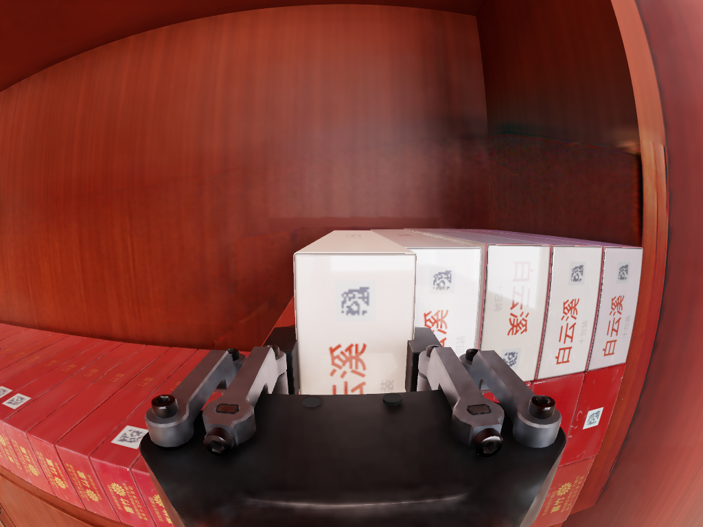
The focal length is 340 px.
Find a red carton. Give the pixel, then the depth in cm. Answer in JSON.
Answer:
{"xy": [42, 388], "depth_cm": 28.1}

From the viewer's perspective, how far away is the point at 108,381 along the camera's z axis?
33.7 cm

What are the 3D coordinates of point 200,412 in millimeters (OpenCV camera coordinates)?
(-36, 36, 71)

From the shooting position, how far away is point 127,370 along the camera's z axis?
37.8 cm

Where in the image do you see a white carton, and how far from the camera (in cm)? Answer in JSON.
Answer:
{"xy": [368, 302], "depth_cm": 12.3}

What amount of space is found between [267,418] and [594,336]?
0.743 feet

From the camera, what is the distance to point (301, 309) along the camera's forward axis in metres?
0.123

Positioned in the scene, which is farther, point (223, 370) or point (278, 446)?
point (223, 370)

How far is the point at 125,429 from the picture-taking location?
0.832 ft

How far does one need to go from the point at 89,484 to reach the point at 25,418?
11.3 cm

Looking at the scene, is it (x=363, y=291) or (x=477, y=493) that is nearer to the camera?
(x=477, y=493)

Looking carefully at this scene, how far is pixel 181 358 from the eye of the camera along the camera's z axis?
43.7cm

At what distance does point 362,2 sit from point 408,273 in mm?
529

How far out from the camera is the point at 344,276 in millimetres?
122

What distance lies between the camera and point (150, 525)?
211mm

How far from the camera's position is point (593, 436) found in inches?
8.04

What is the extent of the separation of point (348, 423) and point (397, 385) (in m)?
0.062

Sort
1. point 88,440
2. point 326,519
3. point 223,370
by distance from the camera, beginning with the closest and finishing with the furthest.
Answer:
point 326,519
point 223,370
point 88,440

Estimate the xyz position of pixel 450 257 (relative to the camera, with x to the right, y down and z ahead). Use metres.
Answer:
(0.053, -0.003, 0.176)
